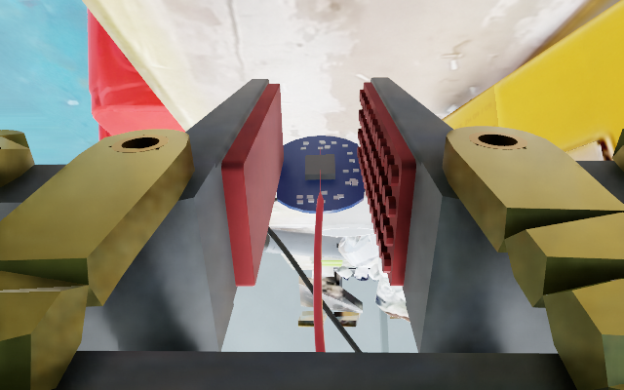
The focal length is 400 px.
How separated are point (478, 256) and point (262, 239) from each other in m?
0.039

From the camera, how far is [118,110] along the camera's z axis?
856 mm

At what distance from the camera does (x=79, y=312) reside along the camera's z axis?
24mm

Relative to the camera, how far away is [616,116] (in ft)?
0.344

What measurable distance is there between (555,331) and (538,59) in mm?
132

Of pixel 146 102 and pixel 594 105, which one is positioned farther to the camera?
pixel 146 102

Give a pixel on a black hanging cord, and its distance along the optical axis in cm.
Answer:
[299, 270], 34.8 cm

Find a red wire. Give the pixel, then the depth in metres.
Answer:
[317, 284], 0.079 metres

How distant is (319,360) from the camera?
24 millimetres

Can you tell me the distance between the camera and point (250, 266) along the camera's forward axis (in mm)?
62

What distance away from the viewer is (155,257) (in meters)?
0.046

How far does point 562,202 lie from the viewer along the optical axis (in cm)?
3.1

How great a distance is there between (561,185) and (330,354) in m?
0.024

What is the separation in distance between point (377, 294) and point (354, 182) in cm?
132.4

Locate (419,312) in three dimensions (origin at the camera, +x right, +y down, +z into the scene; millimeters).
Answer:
(14, 15, 53)

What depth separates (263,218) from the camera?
2.91 inches

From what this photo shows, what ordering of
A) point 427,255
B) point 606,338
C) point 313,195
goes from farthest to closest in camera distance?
1. point 313,195
2. point 427,255
3. point 606,338

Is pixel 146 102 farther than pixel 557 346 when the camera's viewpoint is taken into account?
Yes

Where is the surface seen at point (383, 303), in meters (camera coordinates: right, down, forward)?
(0.243, 0.368, 1.368)
